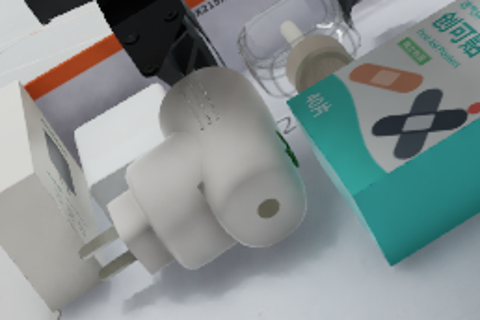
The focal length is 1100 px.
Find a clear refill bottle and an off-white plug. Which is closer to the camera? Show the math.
Clear refill bottle: at (322, 13), depth ≈ 43.1 cm
Off-white plug: at (192, 175), depth ≈ 35.6 cm
Compare the depths: 35.6 < 43.1
Answer: off-white plug
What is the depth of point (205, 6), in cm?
46.1
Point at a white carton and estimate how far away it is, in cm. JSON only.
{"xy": [45, 177], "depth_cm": 38.4}
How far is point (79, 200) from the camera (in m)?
0.42
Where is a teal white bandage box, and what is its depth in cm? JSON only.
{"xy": [404, 121], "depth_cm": 34.2}
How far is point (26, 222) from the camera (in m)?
0.38
